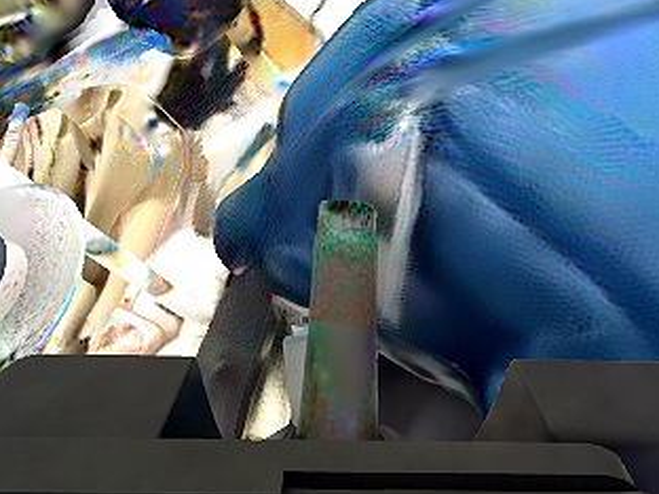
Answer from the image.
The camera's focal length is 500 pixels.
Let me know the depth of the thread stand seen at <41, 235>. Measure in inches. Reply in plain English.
Roughly 9.0 inches from the viewpoint.
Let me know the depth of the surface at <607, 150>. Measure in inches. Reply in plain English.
Roughly 8.3 inches from the viewpoint.
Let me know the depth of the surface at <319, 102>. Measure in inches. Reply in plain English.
Roughly 15.5 inches from the viewpoint.
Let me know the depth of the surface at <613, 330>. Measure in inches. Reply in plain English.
Roughly 7.9 inches from the viewpoint.
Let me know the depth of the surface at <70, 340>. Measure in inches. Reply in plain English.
Roughly 17.5 inches from the viewpoint.
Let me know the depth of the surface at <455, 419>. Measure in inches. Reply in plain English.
Roughly 12.1 inches from the viewpoint.
